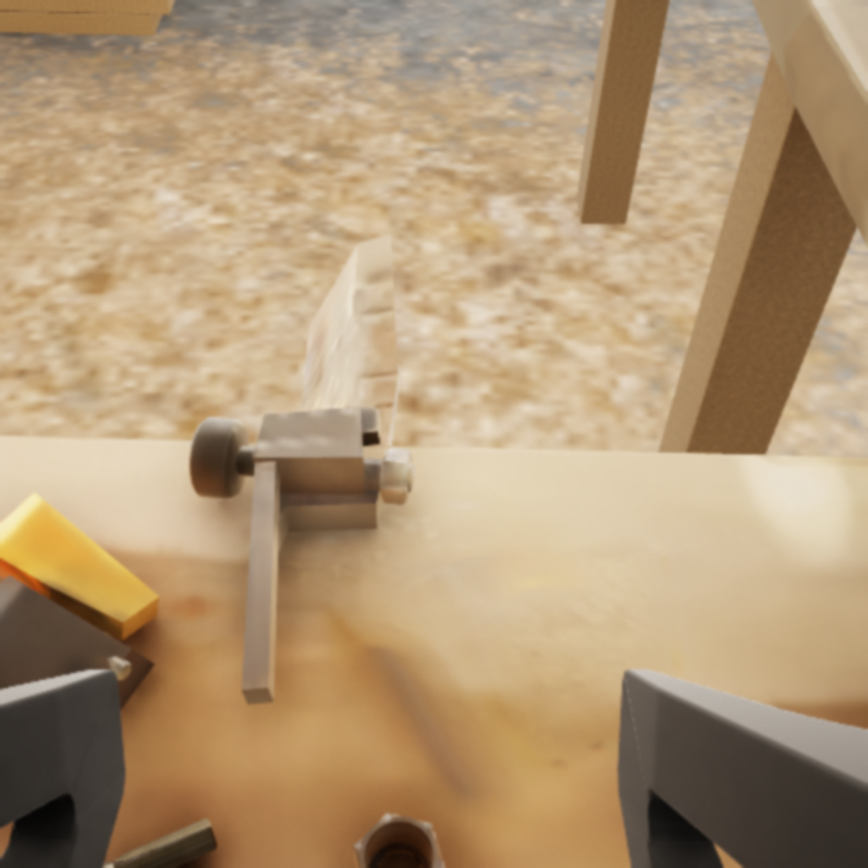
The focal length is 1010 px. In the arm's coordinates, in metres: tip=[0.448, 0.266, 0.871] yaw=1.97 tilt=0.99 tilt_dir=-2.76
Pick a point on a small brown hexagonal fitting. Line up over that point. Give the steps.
Small brown hexagonal fitting: pixel (400, 828)
Going straight down, the gripper lands: below the image
Gap right in the image ~ 0.002 m
Gap up in the image ~ 0.030 m
Image right, in the arm's axes = (cos(yaw), sin(yaw)) = (cos(1.97), sin(1.97)) = (-0.389, 0.921)
Image up, in the arm's axes = (-sin(yaw), cos(yaw)) = (-0.921, -0.389)
Move = gap right * image right + gap up * image up = 0.002 * (-0.389, 0.921) + 0.030 * (-0.921, -0.389) = (-0.028, -0.010) m
Target = tip + move = (0.448, 0.266) + (-0.028, -0.010) = (0.420, 0.256) m
Length of the move = sqrt((-0.028)**2 + (-0.010)**2) = 0.030 m
Already lined up (within 0.02 m)? 0.030 >= 0.02, so no
